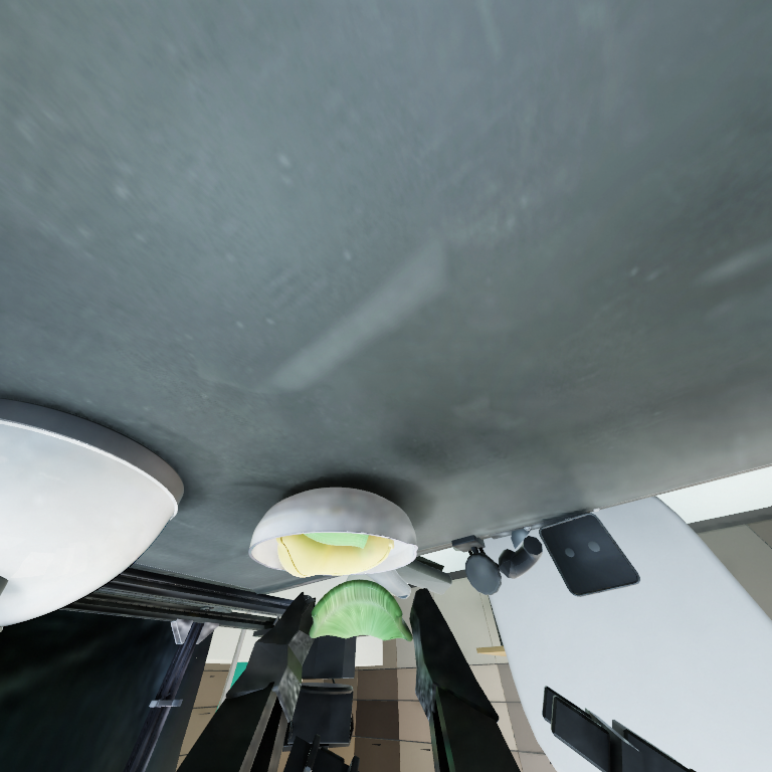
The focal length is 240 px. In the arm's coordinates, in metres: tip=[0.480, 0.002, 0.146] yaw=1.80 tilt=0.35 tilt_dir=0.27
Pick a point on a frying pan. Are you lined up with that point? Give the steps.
Frying pan: at (353, 515)
Going straight down, the gripper lands at: (370, 449)
Gap right in the picture ≈ -0.010 m
Gap up in the picture ≈ -0.025 m
Picture right, in the arm's axes = (cos(yaw), sin(yaw)) = (cos(1.80), sin(1.80)) = (-0.227, 0.974)
Picture up, in the arm's axes = (-sin(yaw), cos(yaw)) = (-0.974, -0.227)
Move = gap right × picture right + gap up × picture up = -0.010 × (-0.227, 0.974) + (-0.025) × (-0.974, -0.227) = (0.027, -0.004) m
New position = tip + move = (0.480, 0.002) + (0.027, -0.004) = (0.507, -0.002) m
Length of the move = √(0.027² + (-0.004)²) = 0.027 m
Lined up (within 0.02 m)? 0.027 ≥ 0.02, so no
